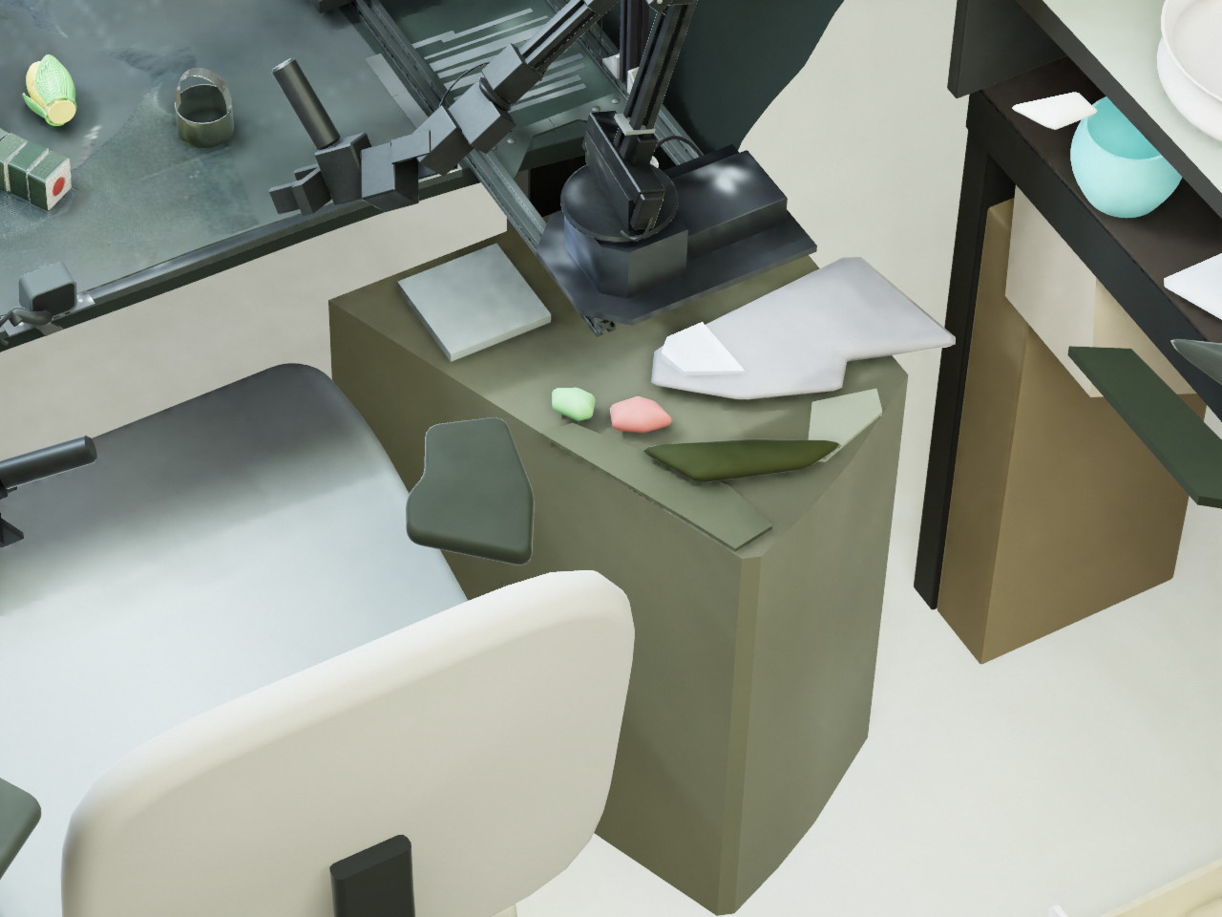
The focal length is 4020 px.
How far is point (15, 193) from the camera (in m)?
3.70
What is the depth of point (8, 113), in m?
3.78
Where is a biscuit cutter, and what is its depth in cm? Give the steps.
Position in the image: (218, 136)
Opposite edges: (200, 67), (206, 147)
Span in pixels = √((206 − 200)² + (147 − 67)²) = 80 px
Real span ≈ 7.8 cm
Depth = focal length × real span / span in pixels = 4020 × 7.8 / 80 = 391.9 cm
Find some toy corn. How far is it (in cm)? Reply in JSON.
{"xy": [59, 82], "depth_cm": 374.4}
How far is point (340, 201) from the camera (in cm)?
348.2
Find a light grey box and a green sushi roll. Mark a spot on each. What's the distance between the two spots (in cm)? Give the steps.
Light grey box: at (477, 306), depth ≈ 387.4 cm
Green sushi roll: at (55, 176), depth ≈ 367.6 cm
Offset across the image ≈ 39.5 cm
Depth offset = 387.4 − 367.6 = 19.8 cm
Distance = √(offset across the image² + depth offset²) = √(39.5² + 19.8²) = 44.2 cm
